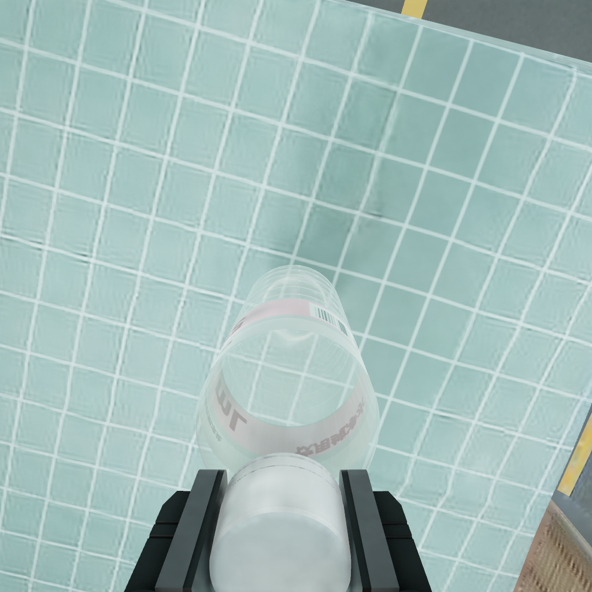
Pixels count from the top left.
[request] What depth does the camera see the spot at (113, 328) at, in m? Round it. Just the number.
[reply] 0.37
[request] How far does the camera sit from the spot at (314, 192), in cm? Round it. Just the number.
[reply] 34
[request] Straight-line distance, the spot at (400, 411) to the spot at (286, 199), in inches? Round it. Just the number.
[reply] 8
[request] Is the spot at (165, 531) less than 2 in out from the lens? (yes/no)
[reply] No.
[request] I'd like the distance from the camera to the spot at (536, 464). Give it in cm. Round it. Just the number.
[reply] 39
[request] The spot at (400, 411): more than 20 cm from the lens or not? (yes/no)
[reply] Yes.
